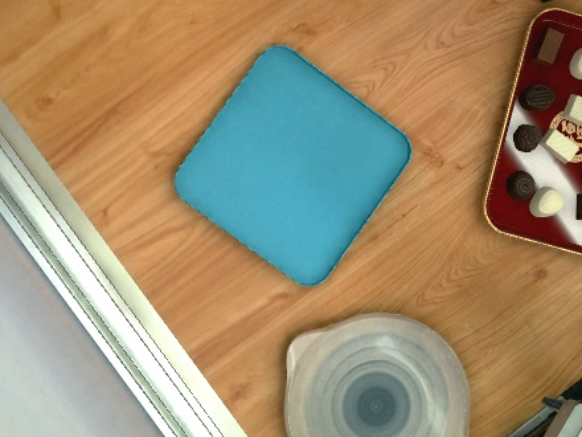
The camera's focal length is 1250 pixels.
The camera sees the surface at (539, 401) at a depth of 1.31 m.
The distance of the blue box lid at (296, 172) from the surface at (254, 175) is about 0.04 m.
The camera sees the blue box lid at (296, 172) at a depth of 1.27 m.
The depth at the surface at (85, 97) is 1.24 m.
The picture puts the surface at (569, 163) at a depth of 1.31 m.
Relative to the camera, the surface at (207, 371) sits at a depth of 1.26 m.
